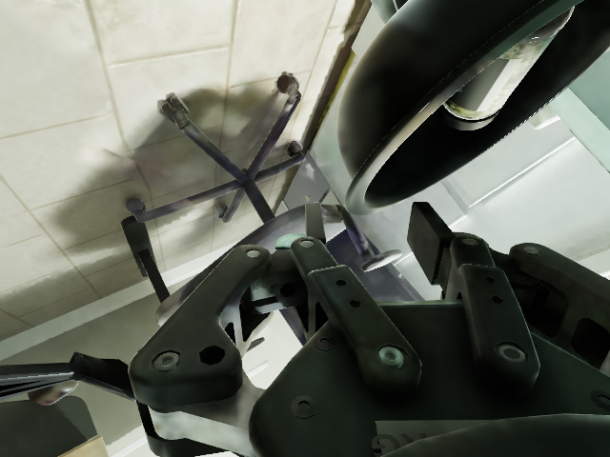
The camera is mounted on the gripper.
Let me know the depth of the black office chair located at (275, 225). A rough figure will do. -> 0.8 m
how far away is the surface at (322, 323) from the camera in this shot
A rough figure will do. -> 0.1 m
From the camera, how far is the surface at (96, 138)? A rough figure will do. -> 0.9 m
Estimate the distance between the camera and the surface at (411, 259). A rough figure will do. -> 1.2 m
